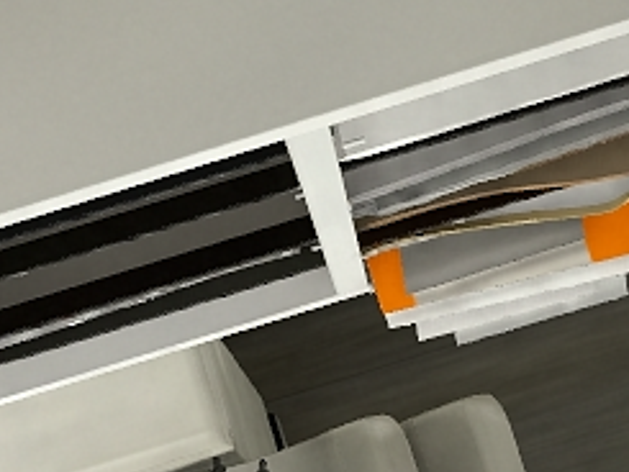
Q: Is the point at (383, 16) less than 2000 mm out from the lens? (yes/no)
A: yes
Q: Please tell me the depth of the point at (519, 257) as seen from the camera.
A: roughly 1197 mm
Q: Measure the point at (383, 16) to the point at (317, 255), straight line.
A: roughly 336 mm
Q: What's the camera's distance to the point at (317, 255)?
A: roughly 1148 mm
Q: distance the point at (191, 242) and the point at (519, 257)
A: roughly 244 mm
